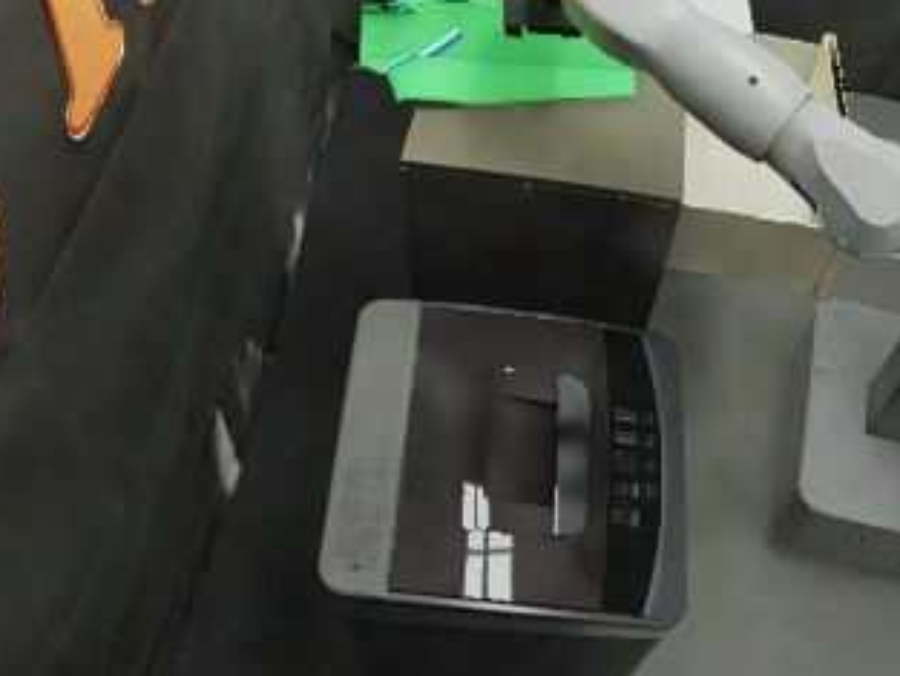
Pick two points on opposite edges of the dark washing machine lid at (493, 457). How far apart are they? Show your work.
Physical size: about 25.9 cm
Edges: (408, 449), (606, 469)
Size in the image = sqrt((606 - 408)^2 + (469 - 449)^2) = 199 px
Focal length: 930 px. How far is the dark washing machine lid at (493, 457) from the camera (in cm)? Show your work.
Depth = focal length * physical size / size in the image = 930 * 25.9 / 199 = 121.0 cm
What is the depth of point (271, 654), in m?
1.760
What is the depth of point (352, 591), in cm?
111.0
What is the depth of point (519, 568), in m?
1.121
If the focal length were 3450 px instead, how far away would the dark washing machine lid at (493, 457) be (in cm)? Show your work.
Depth = focal length * physical size / size in the image = 3450 * 25.9 / 199 = 449.0 cm
